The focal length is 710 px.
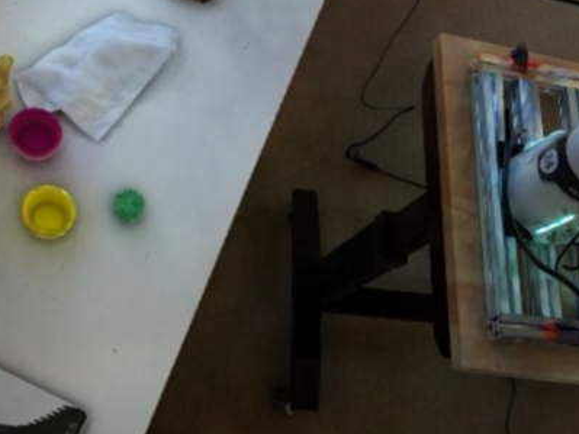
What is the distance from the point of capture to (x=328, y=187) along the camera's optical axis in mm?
2230

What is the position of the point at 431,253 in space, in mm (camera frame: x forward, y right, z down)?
(1288, 248, 66)

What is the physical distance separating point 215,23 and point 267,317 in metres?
1.192

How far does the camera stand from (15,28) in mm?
853

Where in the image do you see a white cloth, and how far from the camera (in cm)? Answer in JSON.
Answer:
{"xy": [103, 95], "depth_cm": 85.4}

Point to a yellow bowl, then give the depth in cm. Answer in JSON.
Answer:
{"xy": [44, 222], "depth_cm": 77.9}

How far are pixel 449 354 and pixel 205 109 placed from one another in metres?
0.590

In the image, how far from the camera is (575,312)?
1.250 meters

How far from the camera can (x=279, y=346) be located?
2.000m

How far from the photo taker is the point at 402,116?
241.7cm

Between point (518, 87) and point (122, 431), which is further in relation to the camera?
point (518, 87)

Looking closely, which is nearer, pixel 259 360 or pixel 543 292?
pixel 543 292

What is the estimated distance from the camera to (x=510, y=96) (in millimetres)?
1345

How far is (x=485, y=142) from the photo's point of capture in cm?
126.3

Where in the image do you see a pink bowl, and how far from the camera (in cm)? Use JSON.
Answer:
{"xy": [29, 127], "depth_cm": 81.1}

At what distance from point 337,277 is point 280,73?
2.580 ft

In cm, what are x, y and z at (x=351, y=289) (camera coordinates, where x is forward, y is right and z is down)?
(166.1, 14.2, 17.0)

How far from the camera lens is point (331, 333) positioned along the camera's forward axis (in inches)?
81.51

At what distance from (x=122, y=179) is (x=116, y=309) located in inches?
6.31

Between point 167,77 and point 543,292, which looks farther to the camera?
point 543,292
